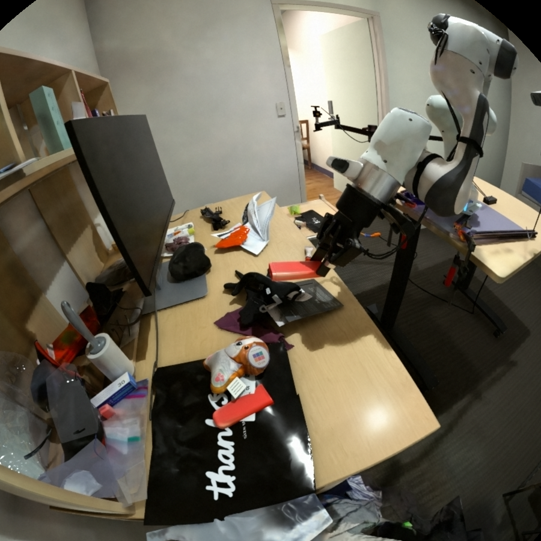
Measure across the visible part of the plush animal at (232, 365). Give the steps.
Real size ≈ 12.7 cm
Edges: (210, 388), (260, 339)
Size in pixels = √((260 - 210)² + (388 - 339)²) = 70 px
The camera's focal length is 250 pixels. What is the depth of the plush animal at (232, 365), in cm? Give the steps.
Depth = focal length · real size / size in pixels = 250 · 12.7 / 70 = 45.4 cm
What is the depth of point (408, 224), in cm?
37.8
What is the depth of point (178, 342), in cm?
58.5
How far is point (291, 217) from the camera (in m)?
1.111
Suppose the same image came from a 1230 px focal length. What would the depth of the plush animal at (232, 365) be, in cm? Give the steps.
Depth = focal length · real size / size in pixels = 1230 · 12.7 / 70 = 223.2 cm
